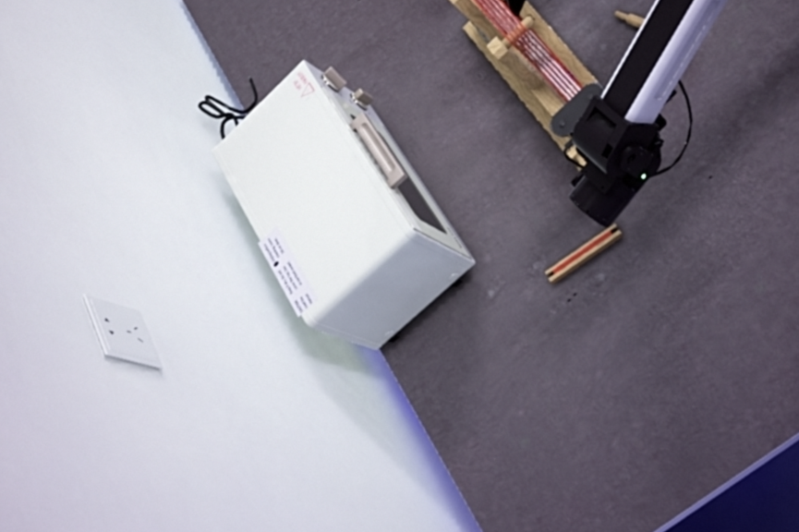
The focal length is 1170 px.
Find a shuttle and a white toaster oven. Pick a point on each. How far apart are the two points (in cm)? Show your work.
Shuttle: pixel (575, 263), depth ≈ 161.2 cm
White toaster oven: pixel (345, 262), depth ≈ 156.7 cm
Difference across the image ≈ 31.6 cm
Depth difference = 161.2 - 156.7 = 4.5 cm
Distance = √(difference across the image² + depth difference²) = √(31.6² + 4.5²) = 31.9 cm
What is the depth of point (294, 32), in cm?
200.6
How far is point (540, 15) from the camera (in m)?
1.754
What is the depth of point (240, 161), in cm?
171.3
